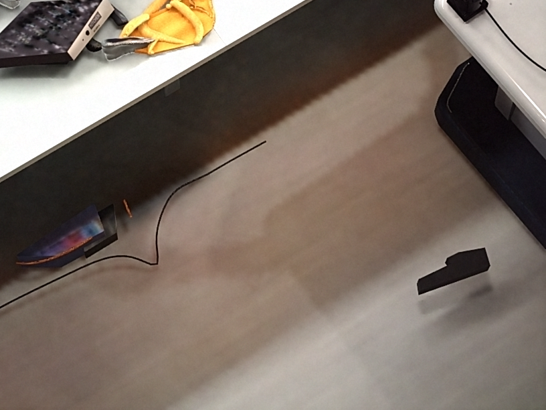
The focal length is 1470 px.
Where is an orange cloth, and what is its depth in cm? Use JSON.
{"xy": [197, 17], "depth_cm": 331.8}
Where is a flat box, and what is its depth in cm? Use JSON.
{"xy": [59, 27], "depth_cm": 326.0}
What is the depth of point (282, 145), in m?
4.032
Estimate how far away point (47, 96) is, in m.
3.278
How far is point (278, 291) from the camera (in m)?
3.871
